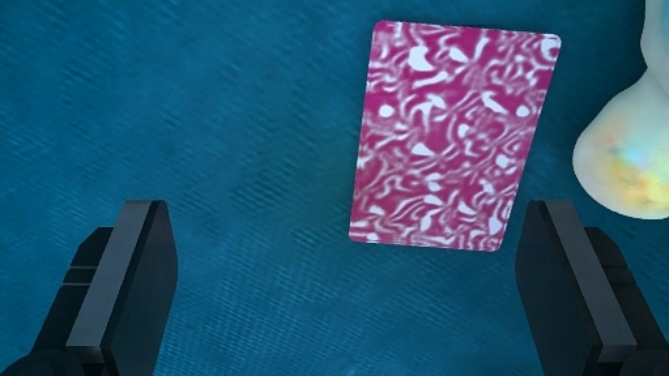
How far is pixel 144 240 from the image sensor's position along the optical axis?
0.115m

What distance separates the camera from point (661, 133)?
18.4 cm

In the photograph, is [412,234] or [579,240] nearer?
[579,240]

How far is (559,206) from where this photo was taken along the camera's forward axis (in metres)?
0.123

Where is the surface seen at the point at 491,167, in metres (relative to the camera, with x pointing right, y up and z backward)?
(0.054, 0.007, -0.228)

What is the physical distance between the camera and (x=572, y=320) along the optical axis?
105 mm

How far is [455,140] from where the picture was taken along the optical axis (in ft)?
0.727

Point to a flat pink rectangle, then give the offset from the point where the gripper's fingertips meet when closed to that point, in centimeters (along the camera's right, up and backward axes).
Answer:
[450, 184], offset (3.8, 1.0, -9.8)

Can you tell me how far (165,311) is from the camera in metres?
0.128

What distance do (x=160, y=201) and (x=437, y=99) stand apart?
114 mm

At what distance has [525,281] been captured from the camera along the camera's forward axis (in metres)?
0.131

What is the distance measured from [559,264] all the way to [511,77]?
4.27 inches

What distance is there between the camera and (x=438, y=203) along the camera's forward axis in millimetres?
237

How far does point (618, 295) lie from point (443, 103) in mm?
113

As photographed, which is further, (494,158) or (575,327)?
(494,158)

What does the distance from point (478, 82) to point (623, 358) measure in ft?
0.407

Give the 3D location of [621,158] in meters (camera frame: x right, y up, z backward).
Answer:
(0.084, 0.009, -0.194)

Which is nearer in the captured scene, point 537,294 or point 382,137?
point 537,294
